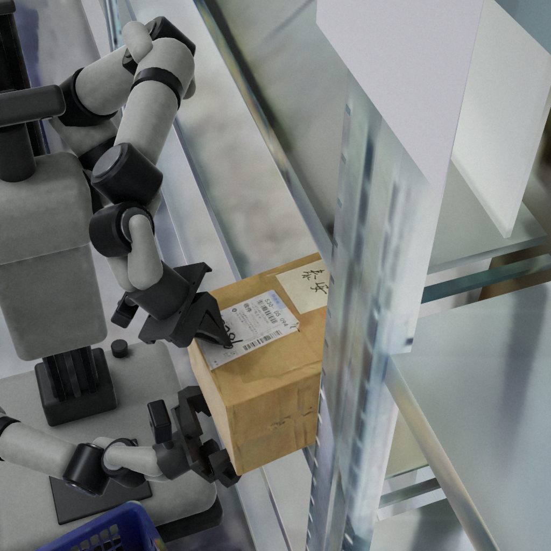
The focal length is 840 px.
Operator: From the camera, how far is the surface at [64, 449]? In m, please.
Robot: 1.21
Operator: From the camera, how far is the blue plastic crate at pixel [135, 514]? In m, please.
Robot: 1.71
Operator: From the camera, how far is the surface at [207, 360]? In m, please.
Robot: 1.01
